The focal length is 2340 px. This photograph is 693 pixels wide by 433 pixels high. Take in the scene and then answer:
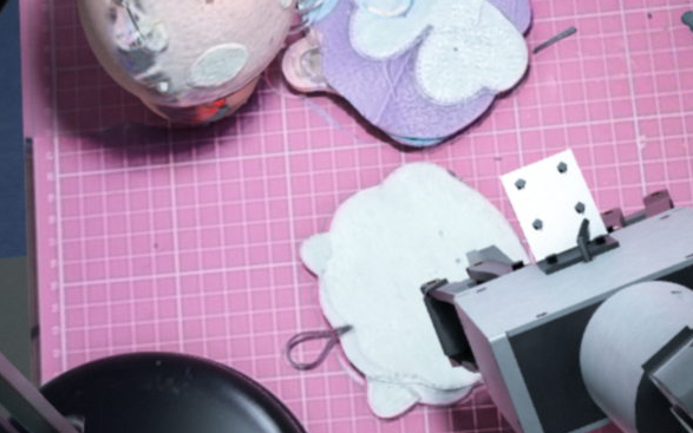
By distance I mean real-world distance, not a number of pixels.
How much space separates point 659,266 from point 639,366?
0.357 feet

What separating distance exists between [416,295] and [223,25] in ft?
0.492

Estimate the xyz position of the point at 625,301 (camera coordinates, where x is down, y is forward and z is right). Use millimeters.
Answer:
(26, 704, 84)

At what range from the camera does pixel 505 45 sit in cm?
100.5

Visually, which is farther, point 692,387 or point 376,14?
point 376,14

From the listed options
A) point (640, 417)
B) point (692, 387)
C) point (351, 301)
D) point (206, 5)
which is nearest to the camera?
point (692, 387)

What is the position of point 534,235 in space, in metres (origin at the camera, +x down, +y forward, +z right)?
(0.007, 0.822, 0.066)

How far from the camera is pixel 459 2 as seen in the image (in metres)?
1.010

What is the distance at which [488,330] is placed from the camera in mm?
751

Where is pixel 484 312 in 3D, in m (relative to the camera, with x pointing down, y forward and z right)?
(0.032, 0.782, 0.046)

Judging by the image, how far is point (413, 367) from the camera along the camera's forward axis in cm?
96.9

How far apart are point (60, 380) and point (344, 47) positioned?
7.32 inches

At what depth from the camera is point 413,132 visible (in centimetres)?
99.3

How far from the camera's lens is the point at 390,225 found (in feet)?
3.247

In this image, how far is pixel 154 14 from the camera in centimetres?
89.9

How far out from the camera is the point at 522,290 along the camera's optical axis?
2.602ft

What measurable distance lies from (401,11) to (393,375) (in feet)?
0.522

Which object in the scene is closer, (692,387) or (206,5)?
(692,387)

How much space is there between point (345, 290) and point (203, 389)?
76mm

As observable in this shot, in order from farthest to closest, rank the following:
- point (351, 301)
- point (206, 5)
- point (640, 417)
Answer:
point (351, 301) > point (206, 5) > point (640, 417)

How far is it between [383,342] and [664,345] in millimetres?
343

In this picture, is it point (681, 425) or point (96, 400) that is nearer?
point (681, 425)

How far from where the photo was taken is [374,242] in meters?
0.988
